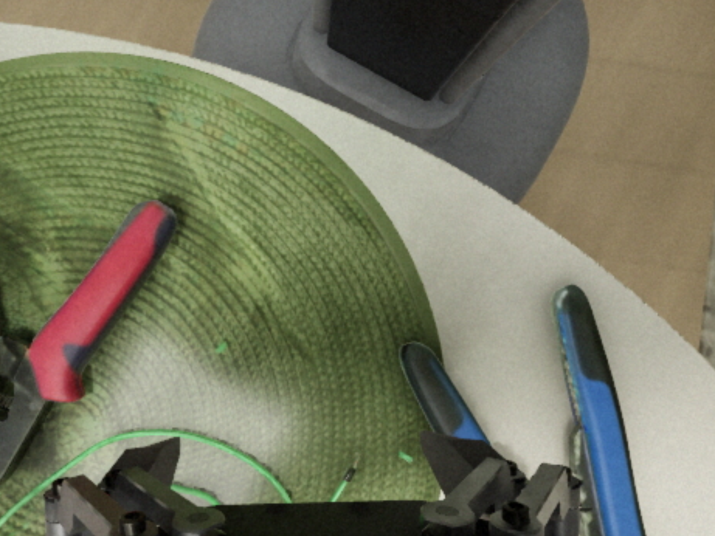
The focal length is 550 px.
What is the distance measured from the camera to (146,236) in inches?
10.00

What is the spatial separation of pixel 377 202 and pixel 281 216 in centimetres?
5.1

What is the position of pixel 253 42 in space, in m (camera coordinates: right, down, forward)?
(-0.149, -0.319, 0.775)

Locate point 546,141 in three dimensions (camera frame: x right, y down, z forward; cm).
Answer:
(26.5, -18.1, 84.8)

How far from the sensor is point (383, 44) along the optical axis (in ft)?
2.038

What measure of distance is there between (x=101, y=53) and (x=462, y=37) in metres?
0.348

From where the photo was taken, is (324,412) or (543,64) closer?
(324,412)

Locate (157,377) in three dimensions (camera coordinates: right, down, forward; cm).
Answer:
(-10.4, 5.6, 27.4)

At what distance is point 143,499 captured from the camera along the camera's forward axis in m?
0.123

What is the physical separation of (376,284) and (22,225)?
188 millimetres

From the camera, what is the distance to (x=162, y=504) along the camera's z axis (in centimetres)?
11.7

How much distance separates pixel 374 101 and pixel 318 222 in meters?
0.466

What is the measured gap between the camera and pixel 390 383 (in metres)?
0.292

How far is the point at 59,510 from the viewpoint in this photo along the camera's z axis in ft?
0.425

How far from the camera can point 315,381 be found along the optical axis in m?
0.286

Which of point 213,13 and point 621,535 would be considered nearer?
point 621,535

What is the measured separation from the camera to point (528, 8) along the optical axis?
1.485ft

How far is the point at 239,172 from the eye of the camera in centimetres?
28.7

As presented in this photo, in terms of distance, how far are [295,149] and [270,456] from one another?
0.160m

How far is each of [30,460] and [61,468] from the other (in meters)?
0.018

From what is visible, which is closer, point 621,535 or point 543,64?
point 621,535
